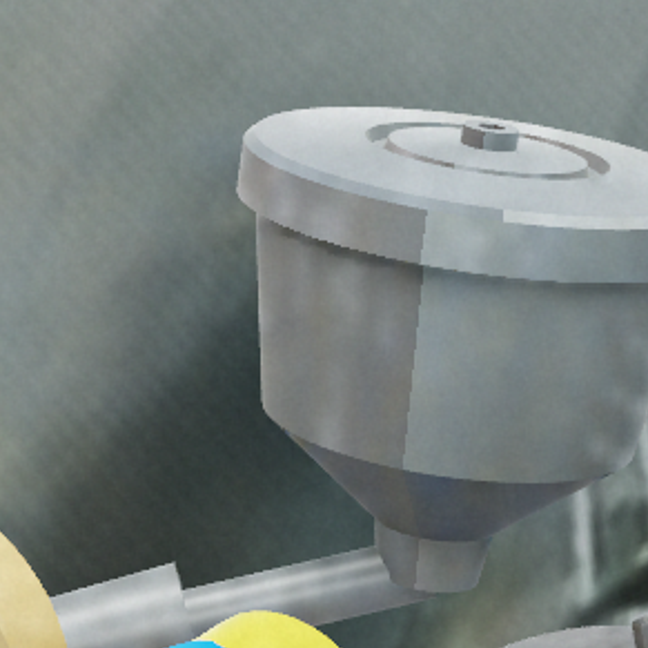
Need depth of the grey spray gun cup at pixel [446, 254] from the camera. Report lengths in mm.
=> 670 mm
checking depth order, the spot at pixel [350, 528] or the spot at pixel [277, 310] nearer the camera?
=> the spot at pixel [277, 310]
I'm wondering how far the grey spray gun cup at pixel [446, 254] is from the spot at pixel [250, 528]. Report lengths in mm.
=> 184 mm
